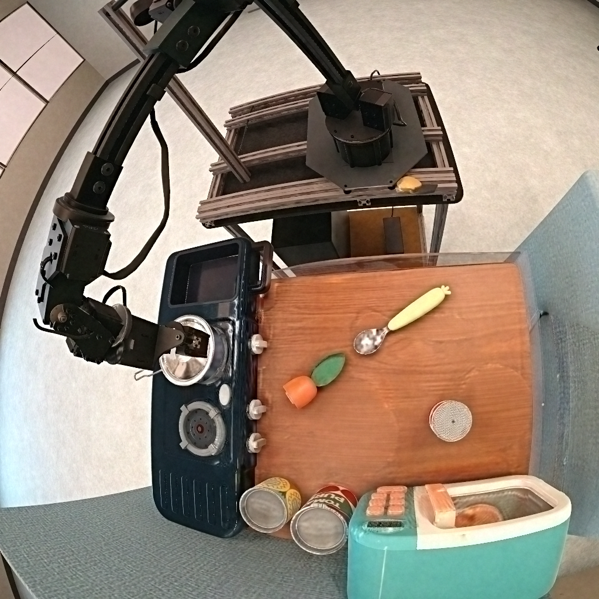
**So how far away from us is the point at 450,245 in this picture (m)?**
1.066m

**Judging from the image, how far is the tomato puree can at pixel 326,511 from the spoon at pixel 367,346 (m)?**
0.213m

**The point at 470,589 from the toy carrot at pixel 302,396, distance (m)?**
0.294m

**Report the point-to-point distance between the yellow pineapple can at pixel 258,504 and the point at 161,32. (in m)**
0.483m

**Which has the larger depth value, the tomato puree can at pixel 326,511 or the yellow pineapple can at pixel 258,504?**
The yellow pineapple can

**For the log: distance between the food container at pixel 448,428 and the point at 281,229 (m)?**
0.618m

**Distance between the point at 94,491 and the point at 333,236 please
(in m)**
1.973m

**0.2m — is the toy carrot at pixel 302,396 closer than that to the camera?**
Nope

